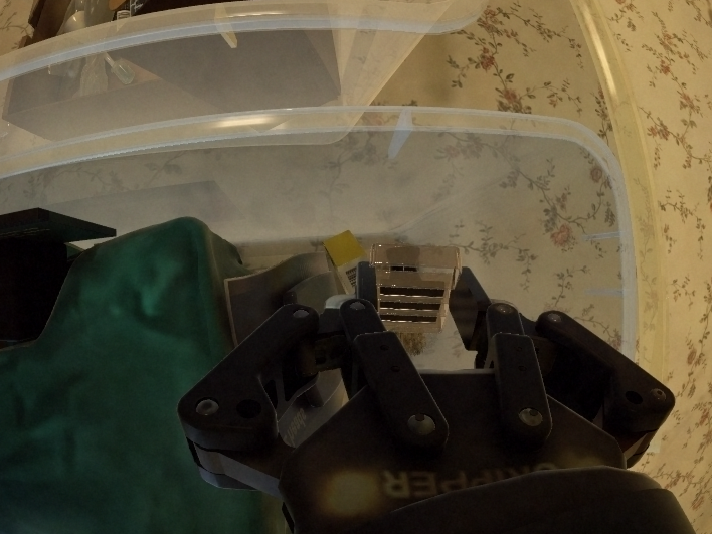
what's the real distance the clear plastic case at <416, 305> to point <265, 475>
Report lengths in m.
Best guess: 0.123m.

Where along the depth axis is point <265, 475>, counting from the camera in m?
That's 0.073m.

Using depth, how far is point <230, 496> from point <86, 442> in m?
They're about 0.080m apart.

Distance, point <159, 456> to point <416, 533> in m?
They're about 0.157m apart.

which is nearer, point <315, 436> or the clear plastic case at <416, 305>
Point <315, 436> is closer.

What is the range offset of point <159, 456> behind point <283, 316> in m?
Around 0.029m deeper.

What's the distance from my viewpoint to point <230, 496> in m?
Looks like 0.145m.

